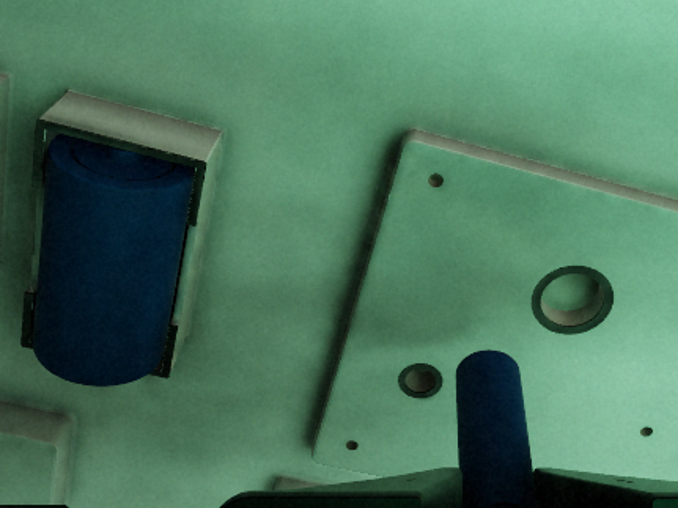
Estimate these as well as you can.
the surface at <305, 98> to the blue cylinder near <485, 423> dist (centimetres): 9.0
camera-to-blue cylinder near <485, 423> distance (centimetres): 19.0
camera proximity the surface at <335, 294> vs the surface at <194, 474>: surface at <335, 294>
